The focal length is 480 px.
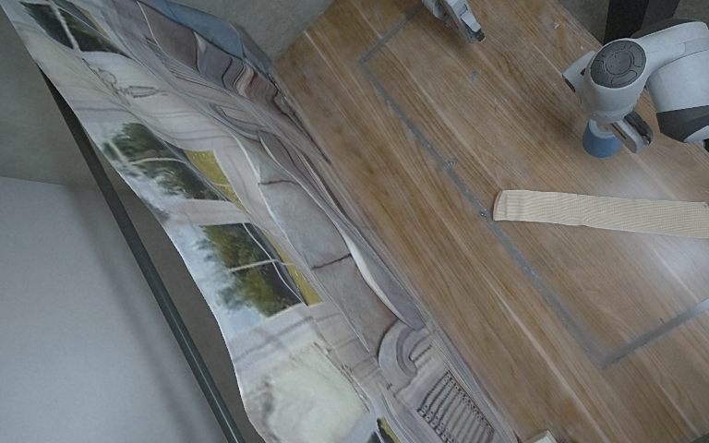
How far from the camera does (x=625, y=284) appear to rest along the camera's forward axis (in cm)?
112.5

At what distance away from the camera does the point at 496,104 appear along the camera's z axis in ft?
4.171

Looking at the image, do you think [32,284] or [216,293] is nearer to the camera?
[216,293]

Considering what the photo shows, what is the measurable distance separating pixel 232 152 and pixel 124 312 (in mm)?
785

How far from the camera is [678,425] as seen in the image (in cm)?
106.8

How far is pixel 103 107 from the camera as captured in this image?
669 mm

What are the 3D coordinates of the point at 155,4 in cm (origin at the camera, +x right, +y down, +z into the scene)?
(-45.9, -50.2, 111.5)

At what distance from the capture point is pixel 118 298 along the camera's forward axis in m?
1.433

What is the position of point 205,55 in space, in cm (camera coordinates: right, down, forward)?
(-37.7, -41.9, 122.1)

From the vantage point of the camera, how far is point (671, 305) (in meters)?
1.086

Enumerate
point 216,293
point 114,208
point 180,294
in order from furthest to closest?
1. point 180,294
2. point 114,208
3. point 216,293

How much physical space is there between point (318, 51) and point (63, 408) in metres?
1.178

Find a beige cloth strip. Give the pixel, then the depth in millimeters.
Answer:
(698,219), 1073 millimeters

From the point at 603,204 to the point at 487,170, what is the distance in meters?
0.286

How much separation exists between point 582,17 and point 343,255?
167.4 centimetres

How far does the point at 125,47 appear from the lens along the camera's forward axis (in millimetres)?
928

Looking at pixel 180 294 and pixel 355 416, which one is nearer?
pixel 355 416

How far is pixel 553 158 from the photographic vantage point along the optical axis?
1206mm
